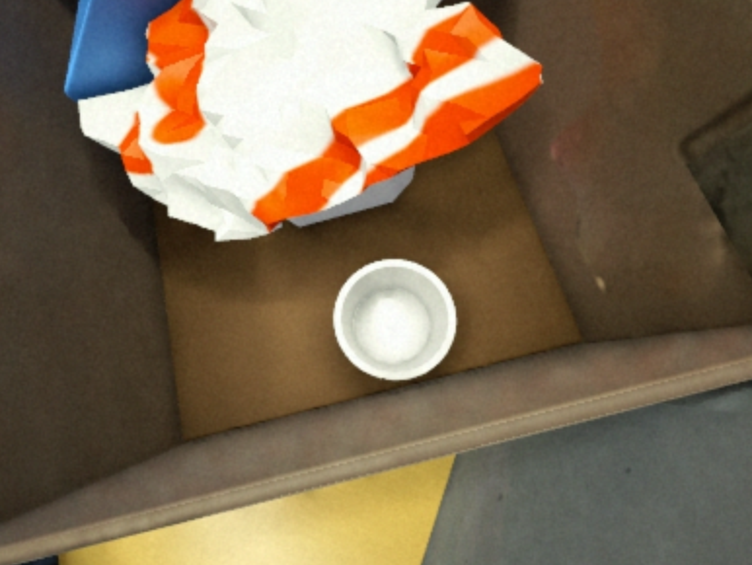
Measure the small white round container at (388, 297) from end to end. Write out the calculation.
Actual size ~ 8.7 cm
Edges: (333, 319), (455, 319)
Size in the image = 455 - 333 = 122 px
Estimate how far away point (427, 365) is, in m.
0.230
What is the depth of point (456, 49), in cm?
18.0
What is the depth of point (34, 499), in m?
0.160
